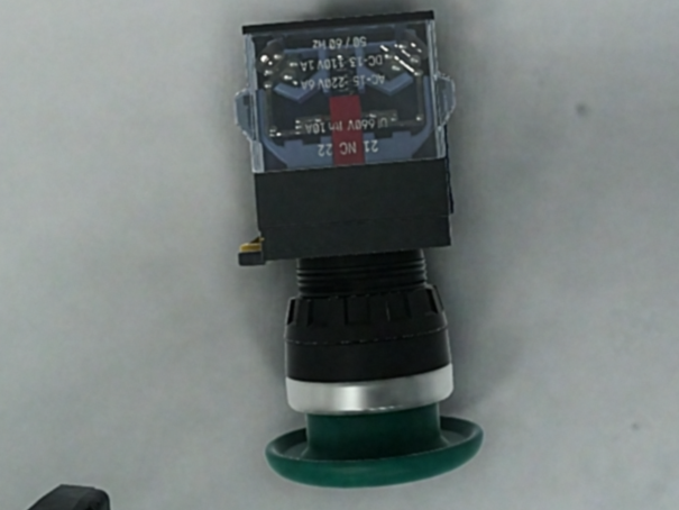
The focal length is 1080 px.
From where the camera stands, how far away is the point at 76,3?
0.659ft

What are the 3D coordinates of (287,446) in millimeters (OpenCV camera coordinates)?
(-9, 34, 194)

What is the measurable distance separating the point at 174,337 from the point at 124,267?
0.054 feet

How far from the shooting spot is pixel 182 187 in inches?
8.05

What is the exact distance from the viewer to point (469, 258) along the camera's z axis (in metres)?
0.203

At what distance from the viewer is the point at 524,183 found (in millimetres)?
201

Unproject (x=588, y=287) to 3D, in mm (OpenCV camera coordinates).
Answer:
(47, 6, 203)

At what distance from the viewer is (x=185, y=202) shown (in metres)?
0.205

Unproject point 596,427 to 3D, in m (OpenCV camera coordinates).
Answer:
(0.049, 0.033, 0.206)

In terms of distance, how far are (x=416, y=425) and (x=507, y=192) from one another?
0.162 ft

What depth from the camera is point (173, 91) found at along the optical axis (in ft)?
0.663

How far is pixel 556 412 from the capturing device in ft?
0.677

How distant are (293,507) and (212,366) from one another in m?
0.031

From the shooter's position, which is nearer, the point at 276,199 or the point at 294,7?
the point at 276,199

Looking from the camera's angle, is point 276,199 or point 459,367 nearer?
point 276,199

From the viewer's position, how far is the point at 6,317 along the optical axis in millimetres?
209

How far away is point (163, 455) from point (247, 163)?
0.058 metres

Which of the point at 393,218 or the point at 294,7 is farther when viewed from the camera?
the point at 294,7

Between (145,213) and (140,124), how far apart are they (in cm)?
1.7

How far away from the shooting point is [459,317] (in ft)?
0.673
